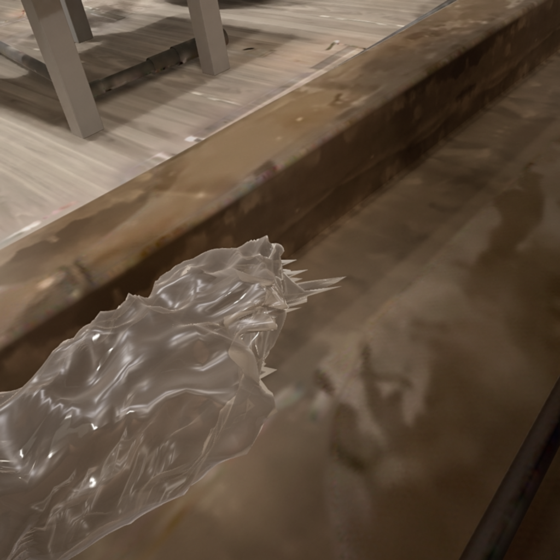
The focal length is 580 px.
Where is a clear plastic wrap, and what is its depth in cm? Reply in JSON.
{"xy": [66, 482], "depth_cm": 24.2}
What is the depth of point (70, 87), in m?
0.86
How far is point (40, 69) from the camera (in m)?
1.13
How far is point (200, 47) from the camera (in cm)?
103.3
